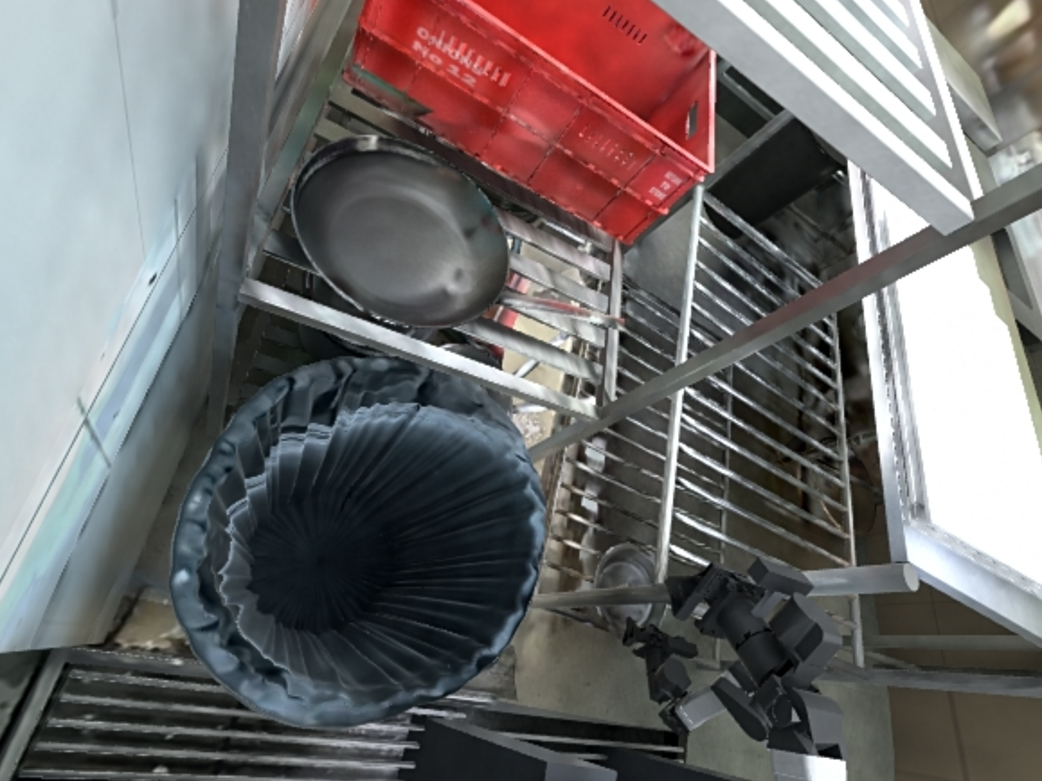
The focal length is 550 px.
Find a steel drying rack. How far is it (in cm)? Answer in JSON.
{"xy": [1028, 612], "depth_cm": 90.0}
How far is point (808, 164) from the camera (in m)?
2.325
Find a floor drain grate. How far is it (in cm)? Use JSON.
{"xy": [105, 659], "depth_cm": 107.6}
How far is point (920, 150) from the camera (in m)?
0.522
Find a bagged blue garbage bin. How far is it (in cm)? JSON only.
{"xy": [296, 538], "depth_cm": 121.2}
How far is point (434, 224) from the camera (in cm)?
91.4
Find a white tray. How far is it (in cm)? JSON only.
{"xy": [947, 447], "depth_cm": 83.3}
